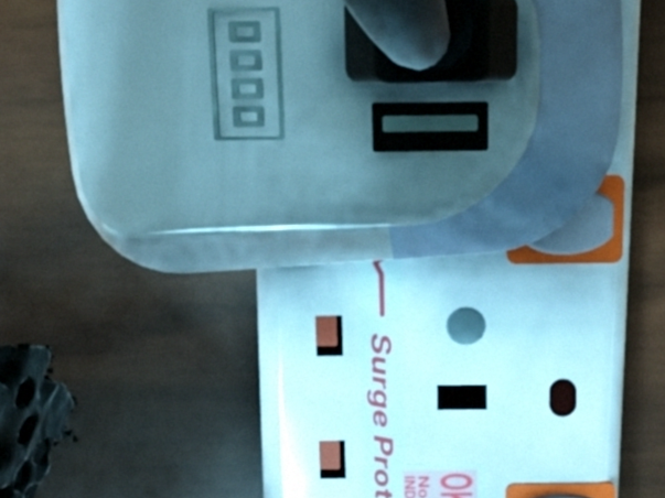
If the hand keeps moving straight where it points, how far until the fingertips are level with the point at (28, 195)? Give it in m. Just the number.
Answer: 0.06
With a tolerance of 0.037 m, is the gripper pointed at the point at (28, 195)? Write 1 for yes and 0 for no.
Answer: 0
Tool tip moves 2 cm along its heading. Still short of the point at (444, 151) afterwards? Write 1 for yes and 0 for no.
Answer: 0
